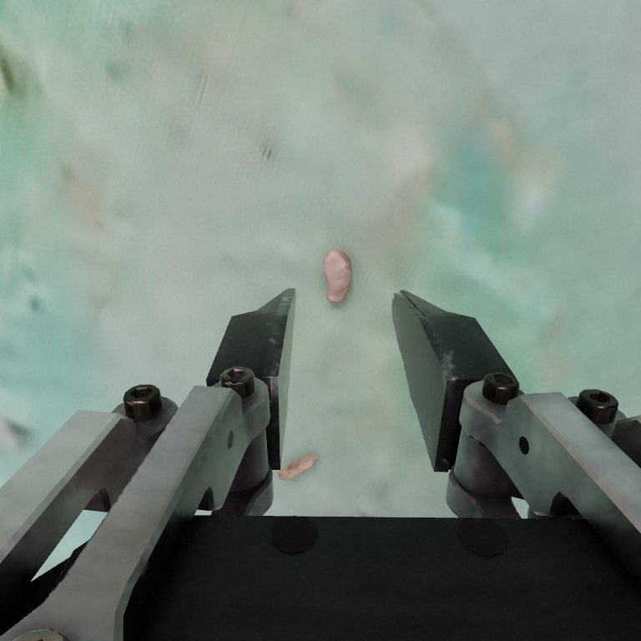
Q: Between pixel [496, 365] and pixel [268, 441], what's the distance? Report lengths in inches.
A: Approximately 1.7 in
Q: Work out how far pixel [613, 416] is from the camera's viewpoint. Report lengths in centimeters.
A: Approximately 6.8 cm
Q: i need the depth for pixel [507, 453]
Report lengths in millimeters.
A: Approximately 66 mm
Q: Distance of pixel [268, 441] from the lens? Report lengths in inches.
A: Approximately 3.4 in
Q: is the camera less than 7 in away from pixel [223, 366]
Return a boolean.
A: True
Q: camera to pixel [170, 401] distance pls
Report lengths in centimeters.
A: Approximately 7.3 cm
